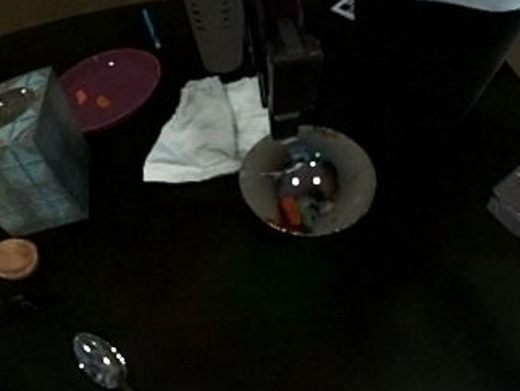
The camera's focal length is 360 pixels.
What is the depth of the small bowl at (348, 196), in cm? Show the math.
Physical size: about 12.3 cm
Edges: (245, 201), (373, 168)
Apparent size = sqrt((373 - 245)^2 + (201 - 168)^2) = 132 px
Depth = focal length * physical size / apparent size = 360 * 12.3 / 132 = 33.5 cm
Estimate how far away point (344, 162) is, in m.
0.36
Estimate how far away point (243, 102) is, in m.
0.46
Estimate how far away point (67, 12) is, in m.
0.68
